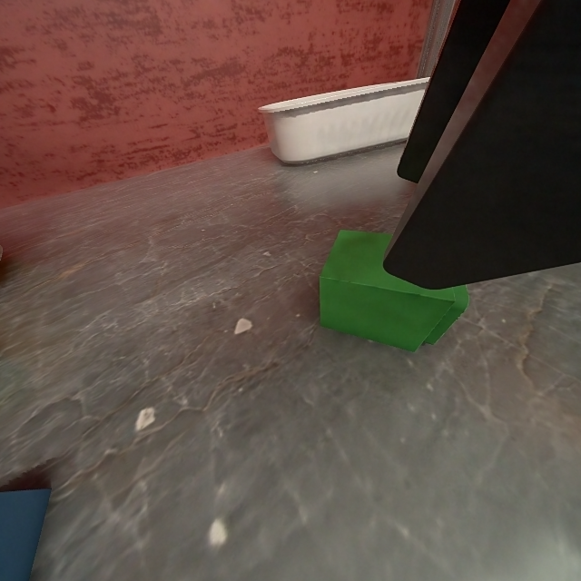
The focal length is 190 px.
**Question:** For this photo, is the spot at (150, 270) or the spot at (394, 151) closer to the camera?
**Answer:** The closer one is the spot at (150, 270).

**Question:** Relative to the camera, is the spot at (158, 221) farther off than the container at (352, 126)? Reply YES or NO.
**Answer:** NO

**Question:** I wonder if the spot at (296, 248) is further away from the camera than the spot at (180, 216). Reply YES or NO.
**Answer:** NO

**Question:** Tell me the distance from the viewpoint to the spot at (385, 217).
**Answer:** It's roughly 14.6 cm from the lens.

**Question:** Calculate the distance from the spot at (296, 248) to the container at (352, 126).
**Answer:** That's roughly 23.3 cm.

**Question:** What's the range from the camera to the spot at (561, 283)?
**Answer:** 8.6 cm, roughly.

**Question:** If I drew a straight line from the spot at (150, 270) to the spot at (561, 283), how long would it be?
**Answer:** Around 23.4 cm.

**Question:** How long would a straight line from the spot at (180, 216) to the spot at (385, 217) be?
**Answer:** It comes to 20.2 cm.

